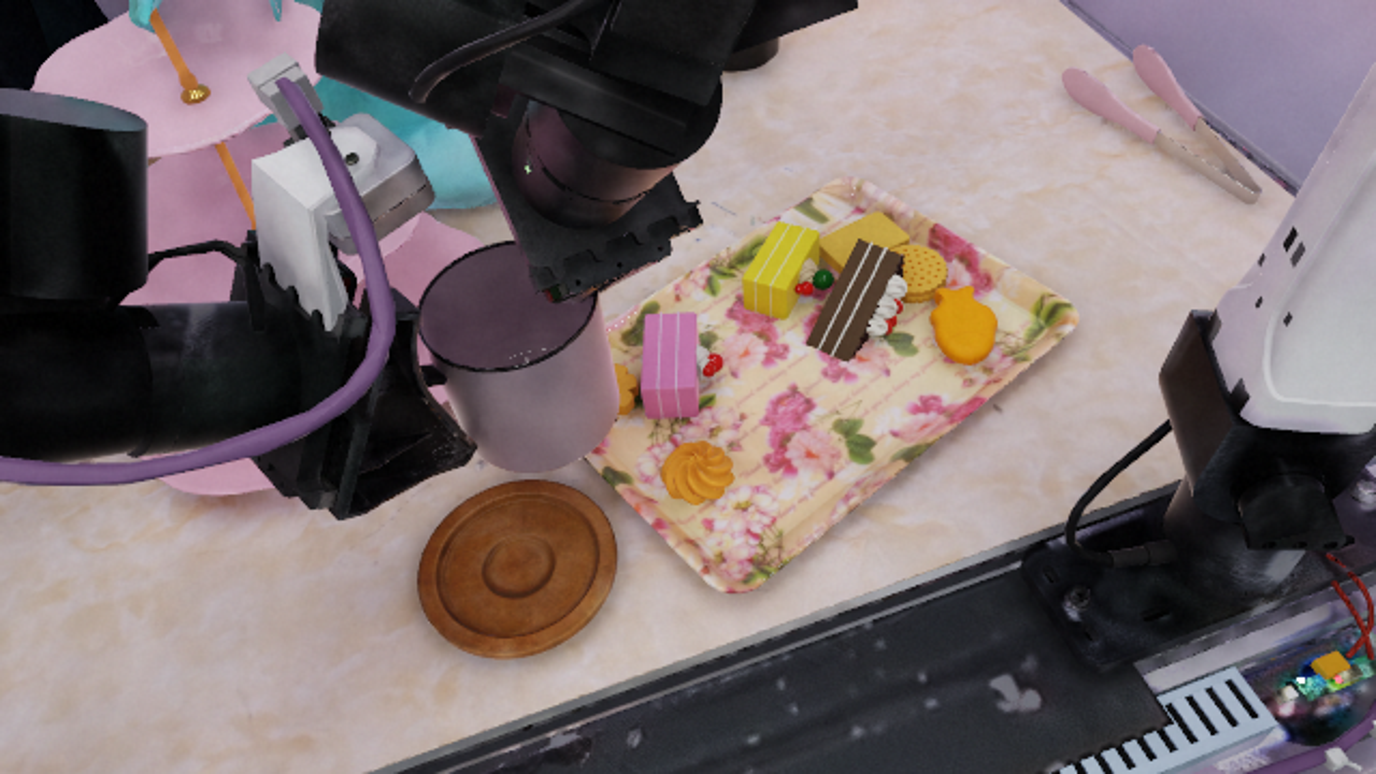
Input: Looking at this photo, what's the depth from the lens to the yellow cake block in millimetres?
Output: 656 millimetres
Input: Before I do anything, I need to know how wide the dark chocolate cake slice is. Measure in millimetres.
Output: 46 millimetres
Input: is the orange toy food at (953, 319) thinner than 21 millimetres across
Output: no
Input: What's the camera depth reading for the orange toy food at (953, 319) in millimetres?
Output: 638 millimetres
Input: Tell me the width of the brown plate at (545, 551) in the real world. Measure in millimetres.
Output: 110 millimetres
